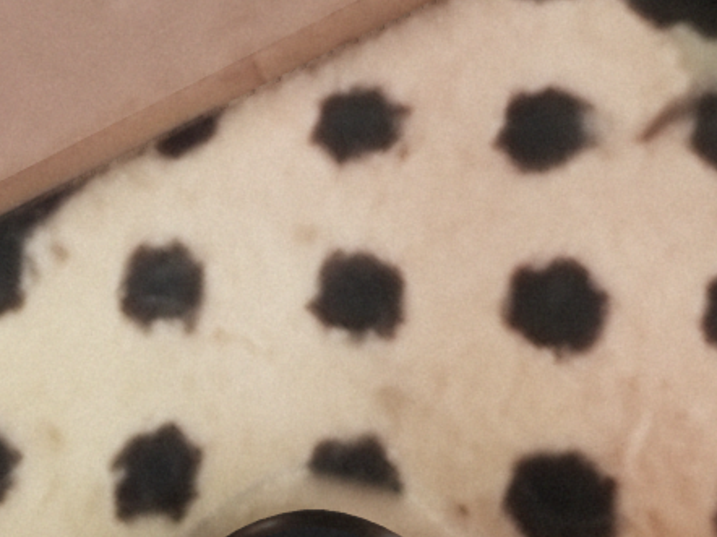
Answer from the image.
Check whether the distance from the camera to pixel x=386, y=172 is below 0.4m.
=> yes
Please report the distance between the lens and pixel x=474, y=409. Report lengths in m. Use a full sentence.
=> The range from the camera to pixel x=474, y=409 is 0.193m.
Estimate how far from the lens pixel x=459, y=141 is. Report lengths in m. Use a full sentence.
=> The camera sees pixel x=459, y=141 at a depth of 0.208m.
